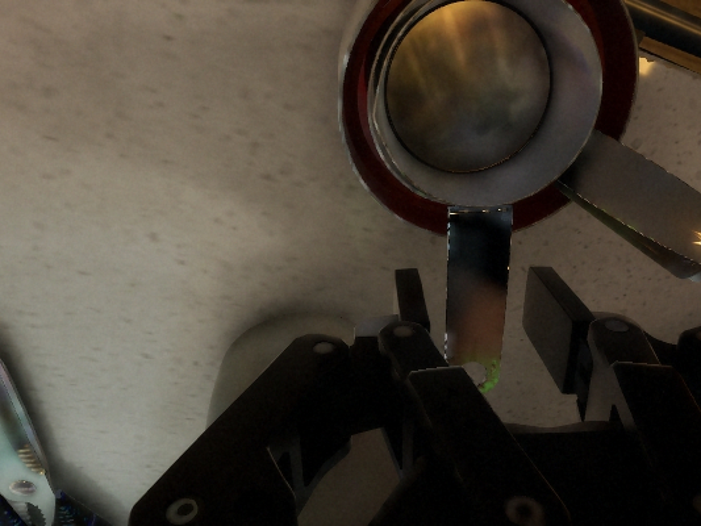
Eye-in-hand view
| the metallic measuring cup at (x=438, y=108) depth from viewpoint | 162 mm |
| camera proximity the spot at (x=171, y=487) vs the spot at (x=165, y=459) | The spot at (x=171, y=487) |
| depth at the spot at (x=689, y=204) | 159 mm |
| viewer distance to the spot at (x=297, y=353) | 118 mm |
